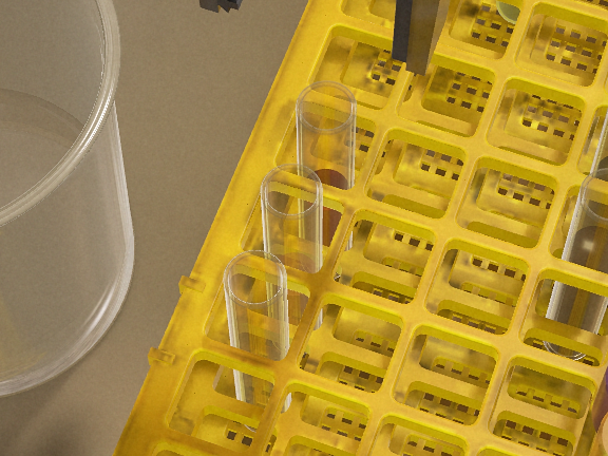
- How far does the tube at (x=595, y=217) lie from the point of view of this shot? Use cm. Number only.
= 36.2
- Could you check if the surface at (x=548, y=426) is closer to the camera than 20 cm?
= No.
- From this vantage point, how far off is the surface at (x=468, y=305)? Use cm. Number only.
= 40.3
